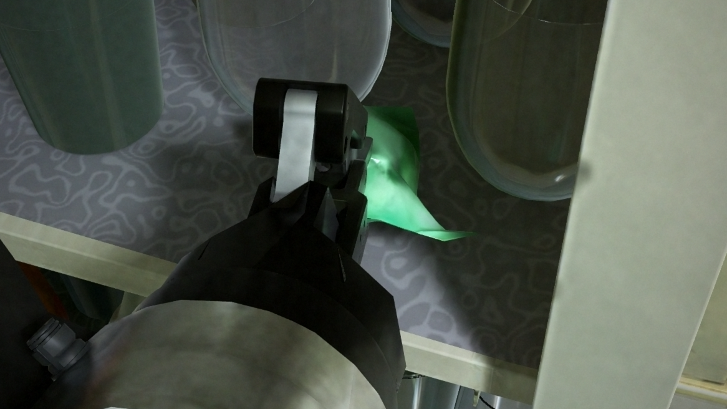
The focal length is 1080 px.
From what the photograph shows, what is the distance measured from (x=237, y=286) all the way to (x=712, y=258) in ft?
0.452

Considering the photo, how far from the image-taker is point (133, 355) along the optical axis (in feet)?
0.710

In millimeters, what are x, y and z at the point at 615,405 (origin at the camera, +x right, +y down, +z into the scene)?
(87, 70, 374)

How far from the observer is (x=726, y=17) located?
24.7 cm

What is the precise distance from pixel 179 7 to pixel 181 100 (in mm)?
73

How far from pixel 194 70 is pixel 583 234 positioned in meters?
0.282

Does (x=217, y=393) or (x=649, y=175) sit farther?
(x=649, y=175)

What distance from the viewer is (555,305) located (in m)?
0.346

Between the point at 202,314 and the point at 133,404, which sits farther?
the point at 202,314

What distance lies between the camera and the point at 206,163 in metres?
0.500

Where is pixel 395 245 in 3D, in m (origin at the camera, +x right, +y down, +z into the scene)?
(0.014, 0.018, 0.466)

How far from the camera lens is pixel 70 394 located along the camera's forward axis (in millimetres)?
209

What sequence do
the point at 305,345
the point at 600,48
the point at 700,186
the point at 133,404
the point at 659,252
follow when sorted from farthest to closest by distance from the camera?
1. the point at 659,252
2. the point at 700,186
3. the point at 600,48
4. the point at 305,345
5. the point at 133,404

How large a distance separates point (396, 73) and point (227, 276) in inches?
11.62

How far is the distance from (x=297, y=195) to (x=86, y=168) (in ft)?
0.735

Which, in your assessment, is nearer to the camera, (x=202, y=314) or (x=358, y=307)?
(x=202, y=314)

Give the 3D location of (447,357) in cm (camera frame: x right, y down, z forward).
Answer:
(3.4, 6.1, 43.2)

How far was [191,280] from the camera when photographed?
262 mm

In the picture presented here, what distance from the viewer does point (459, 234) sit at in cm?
41.2

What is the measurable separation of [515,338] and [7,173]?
24.5 cm

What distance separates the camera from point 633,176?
29.3 centimetres

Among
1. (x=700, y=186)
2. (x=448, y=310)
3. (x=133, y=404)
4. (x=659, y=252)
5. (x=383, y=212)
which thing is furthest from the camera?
(x=448, y=310)

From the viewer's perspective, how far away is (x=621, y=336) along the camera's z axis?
0.345 meters
